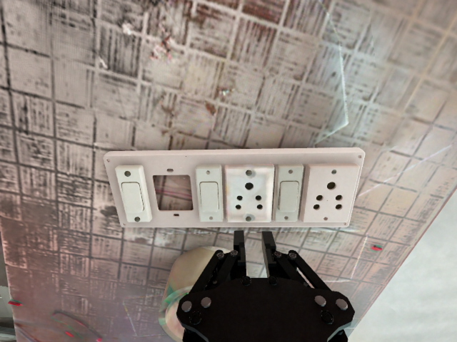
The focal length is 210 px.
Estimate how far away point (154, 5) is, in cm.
15.4
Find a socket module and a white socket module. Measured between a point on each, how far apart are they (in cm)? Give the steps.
Socket module: pixel (326, 192), depth ≈ 18.2 cm
White socket module: pixel (255, 187), depth ≈ 18.3 cm
Gap across the image ≈ 6.2 cm
Depth gap = 18.3 - 18.2 = 0.1 cm
Distance = √(gap across the image² + depth gap²) = √(6.2² + 0.1²) = 6.2 cm
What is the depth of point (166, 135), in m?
0.189
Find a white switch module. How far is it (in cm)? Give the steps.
Pixel: (288, 185)
Edges: (274, 191), (300, 193)
Apparent size = √((300 - 274)² + (193 - 191)²) = 26 px
True size ≈ 2.3 cm
Depth = focal length × true size / apparent size = 210 × 2.3 / 26 = 18.6 cm
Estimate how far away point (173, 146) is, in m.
0.194
